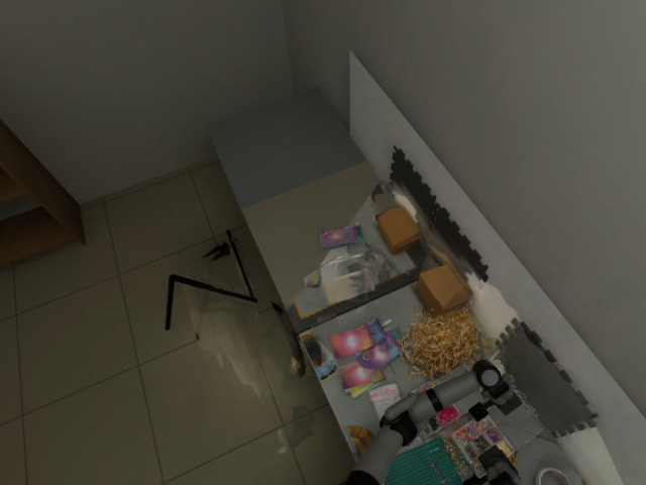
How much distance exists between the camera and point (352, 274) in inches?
65.27

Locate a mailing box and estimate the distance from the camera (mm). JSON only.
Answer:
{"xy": [397, 241], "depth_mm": 1653}

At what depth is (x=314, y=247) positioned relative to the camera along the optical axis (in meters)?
1.735

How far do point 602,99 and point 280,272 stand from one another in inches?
47.20

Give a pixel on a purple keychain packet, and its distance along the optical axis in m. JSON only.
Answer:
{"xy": [386, 352], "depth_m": 1.491}

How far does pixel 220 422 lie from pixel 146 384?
454 mm

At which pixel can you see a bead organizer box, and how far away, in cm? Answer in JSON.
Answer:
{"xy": [517, 429], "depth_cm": 134.4}

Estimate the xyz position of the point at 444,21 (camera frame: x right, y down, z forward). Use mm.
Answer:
(315, -571, 1098)

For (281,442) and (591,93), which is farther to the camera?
(281,442)

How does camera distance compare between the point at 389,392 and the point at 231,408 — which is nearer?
the point at 389,392

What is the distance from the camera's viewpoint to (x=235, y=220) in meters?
2.718

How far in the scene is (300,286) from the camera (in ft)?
5.403

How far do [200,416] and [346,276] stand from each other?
111.6cm

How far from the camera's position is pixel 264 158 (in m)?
2.002

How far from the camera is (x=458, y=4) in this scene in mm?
1024

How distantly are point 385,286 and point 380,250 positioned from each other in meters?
0.162

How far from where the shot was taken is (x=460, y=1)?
101.3cm

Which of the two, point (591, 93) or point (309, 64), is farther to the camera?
point (309, 64)

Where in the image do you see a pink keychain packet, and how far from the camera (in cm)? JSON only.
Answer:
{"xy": [338, 341], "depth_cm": 152.1}

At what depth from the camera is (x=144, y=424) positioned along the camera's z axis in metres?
2.107

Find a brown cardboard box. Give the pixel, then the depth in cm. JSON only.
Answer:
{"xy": [434, 283], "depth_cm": 148.4}

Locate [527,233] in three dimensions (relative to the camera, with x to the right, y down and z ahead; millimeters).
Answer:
(538, -23, 1116)
